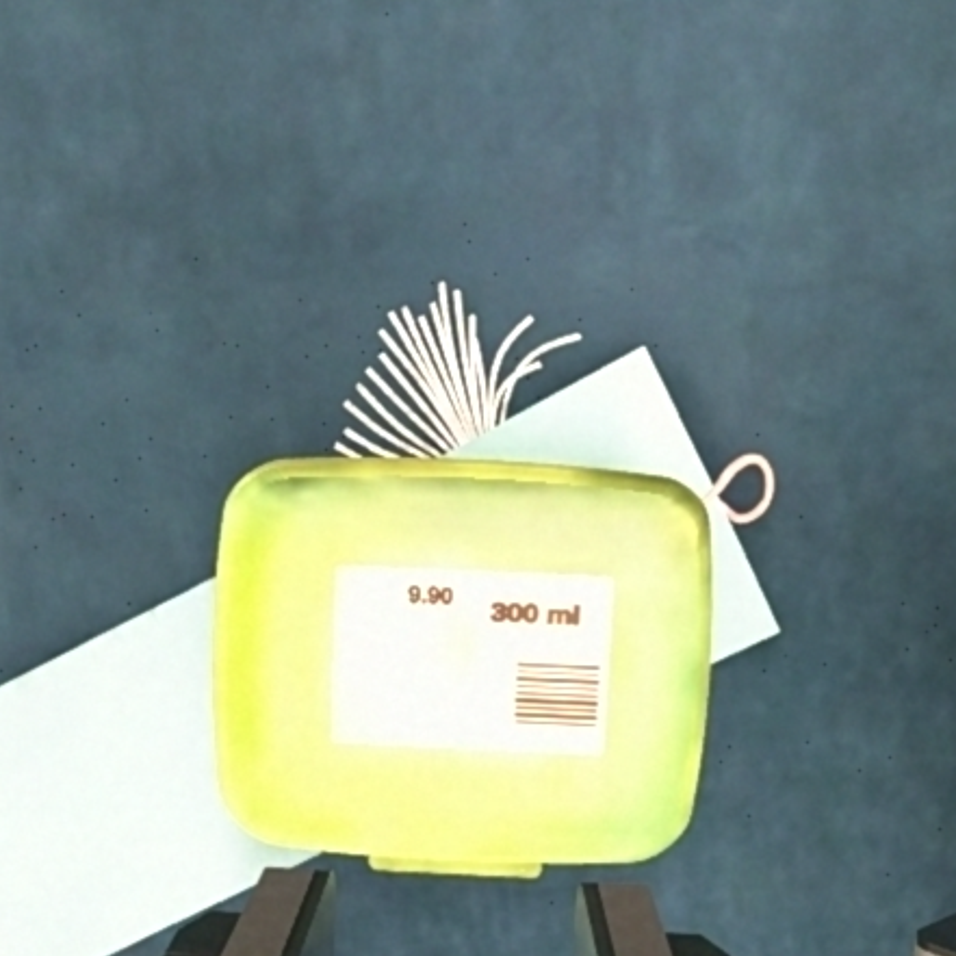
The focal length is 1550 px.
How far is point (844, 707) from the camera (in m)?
0.347
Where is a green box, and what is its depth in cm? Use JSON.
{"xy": [521, 644], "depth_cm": 27.4}
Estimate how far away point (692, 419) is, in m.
0.338
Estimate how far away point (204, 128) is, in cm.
33.2
